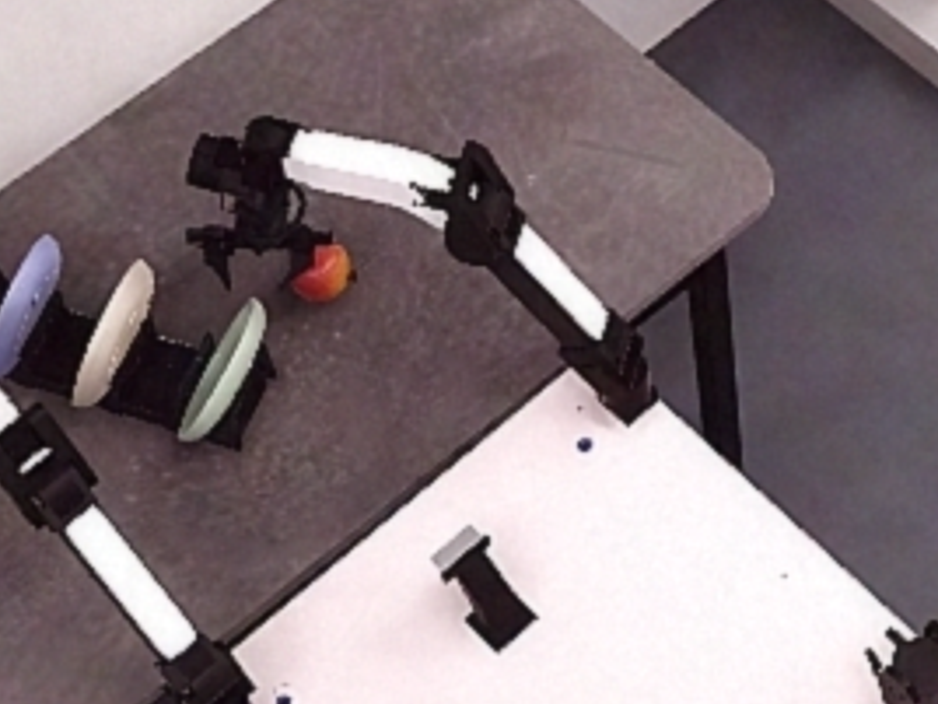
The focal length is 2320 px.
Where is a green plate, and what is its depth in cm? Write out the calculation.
Position in the image: (215, 401)
Endpoints: (191, 440), (259, 305)
Apparent size = √((259 - 191)² + (440 - 305)²) = 151 px
Physical size ≈ 18.0 cm
Depth = focal length × physical size / apparent size = 2320 × 18.0 / 151 = 276.6 cm
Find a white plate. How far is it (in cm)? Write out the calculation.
Position in the image: (117, 337)
Endpoints: (79, 405), (149, 266)
Apparent size = √((149 - 79)² + (405 - 266)²) = 156 px
Physical size ≈ 18.8 cm
Depth = focal length × physical size / apparent size = 2320 × 18.8 / 156 = 279.6 cm
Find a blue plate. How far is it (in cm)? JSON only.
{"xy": [36, 285], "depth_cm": 284.2}
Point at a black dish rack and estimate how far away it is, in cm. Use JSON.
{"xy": [169, 380], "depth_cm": 292.5}
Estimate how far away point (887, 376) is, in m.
3.646
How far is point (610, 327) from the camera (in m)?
2.703
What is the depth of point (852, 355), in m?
3.675
